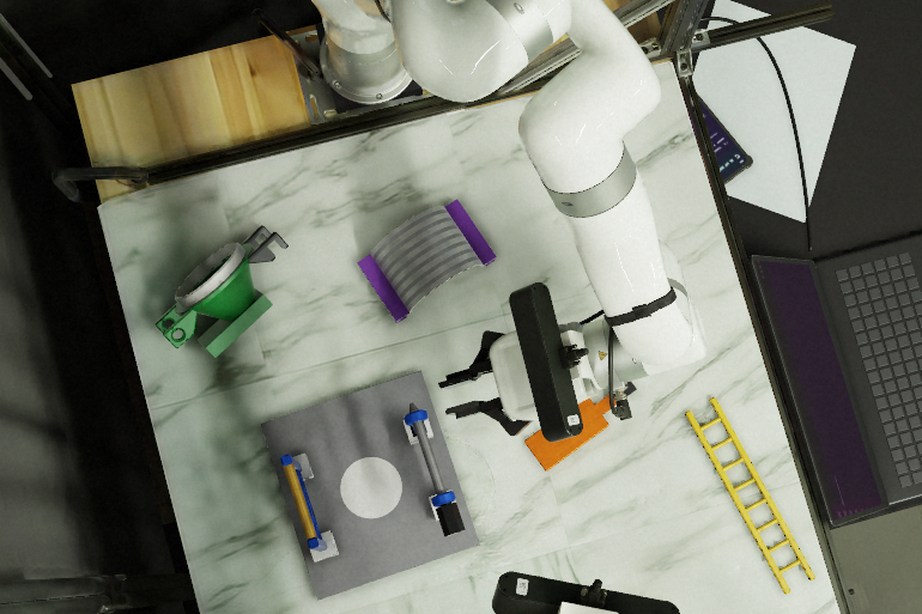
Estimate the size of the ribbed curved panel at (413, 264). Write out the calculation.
Actual size ~ 15.1 cm
Opposite edges: (374, 291), (473, 225)
Apparent size = sqrt((473 - 374)**2 + (291 - 225)**2) = 119 px
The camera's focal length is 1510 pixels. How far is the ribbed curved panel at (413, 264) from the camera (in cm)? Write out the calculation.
Distance from the camera = focal length * actual size / apparent size = 1510 * 15.1 / 119 = 191.6 cm
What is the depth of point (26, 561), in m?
1.683
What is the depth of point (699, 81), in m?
2.189
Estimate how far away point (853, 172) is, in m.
2.185
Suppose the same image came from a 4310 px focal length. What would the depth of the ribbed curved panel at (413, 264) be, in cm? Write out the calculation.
Distance from the camera = focal length * actual size / apparent size = 4310 * 15.1 / 119 = 546.9 cm
